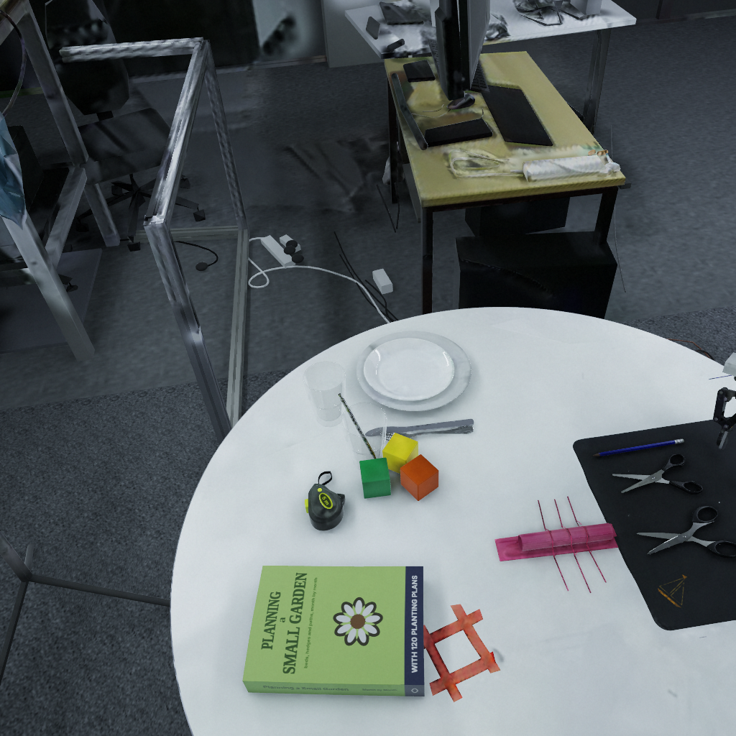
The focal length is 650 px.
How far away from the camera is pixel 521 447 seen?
1.237 m

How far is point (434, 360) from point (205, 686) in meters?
0.756

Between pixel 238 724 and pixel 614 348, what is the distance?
3.361ft

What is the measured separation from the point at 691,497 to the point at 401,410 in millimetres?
537

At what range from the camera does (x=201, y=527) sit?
1.153 meters

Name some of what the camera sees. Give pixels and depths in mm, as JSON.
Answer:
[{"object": "small white plate", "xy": [405, 357], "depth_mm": 1411}, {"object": "green book", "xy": [361, 652], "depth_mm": 935}, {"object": "orange-red cube", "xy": [424, 477], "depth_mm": 1139}, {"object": "scissors", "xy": [667, 544], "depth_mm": 1065}, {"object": "pink holder", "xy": [602, 533], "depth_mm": 1066}, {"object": "black round tape measure", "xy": [318, 503], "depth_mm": 1129}]

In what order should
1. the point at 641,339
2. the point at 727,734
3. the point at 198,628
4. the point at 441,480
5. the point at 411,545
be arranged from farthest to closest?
the point at 641,339 > the point at 441,480 > the point at 411,545 > the point at 198,628 > the point at 727,734

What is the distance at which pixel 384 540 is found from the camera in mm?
1112

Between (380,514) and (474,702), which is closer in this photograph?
(474,702)

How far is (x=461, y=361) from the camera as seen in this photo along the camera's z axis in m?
1.386

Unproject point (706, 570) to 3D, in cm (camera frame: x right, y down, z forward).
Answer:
(53.5, 32.0, 103.5)

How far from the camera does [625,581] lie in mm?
1032

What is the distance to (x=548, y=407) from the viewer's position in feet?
4.281

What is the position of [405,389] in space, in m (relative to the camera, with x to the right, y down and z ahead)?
(0.077, 0.043, 1.343)

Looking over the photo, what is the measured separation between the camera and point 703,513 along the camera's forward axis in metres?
1.108

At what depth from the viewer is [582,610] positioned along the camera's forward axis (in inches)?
39.49

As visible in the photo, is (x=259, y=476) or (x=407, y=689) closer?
(x=407, y=689)

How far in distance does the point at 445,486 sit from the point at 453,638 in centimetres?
27.8
